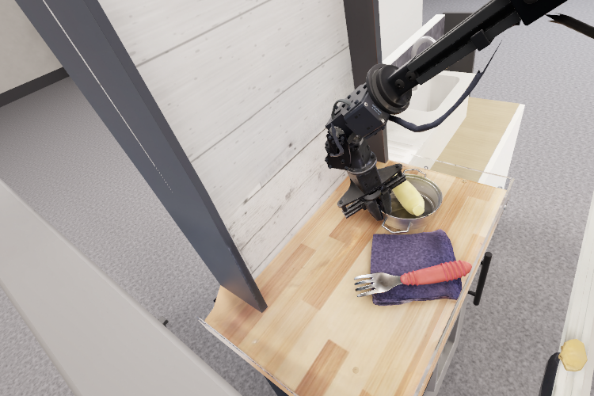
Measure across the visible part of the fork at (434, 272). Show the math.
Actual size ≈ 12.9 cm
Opposite edges: (365, 285), (472, 266)
Apparent size = √((472 − 365)² + (285 − 266)²) = 109 px
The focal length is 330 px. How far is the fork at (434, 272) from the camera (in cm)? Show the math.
Depth = focal length × actual size / apparent size = 330 × 12.9 / 109 = 39.1 cm
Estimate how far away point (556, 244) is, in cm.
109.3
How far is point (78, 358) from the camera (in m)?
0.163
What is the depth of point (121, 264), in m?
1.379
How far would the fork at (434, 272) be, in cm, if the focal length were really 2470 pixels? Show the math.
Depth = focal length × actual size / apparent size = 2470 × 12.9 / 109 = 292.3 cm
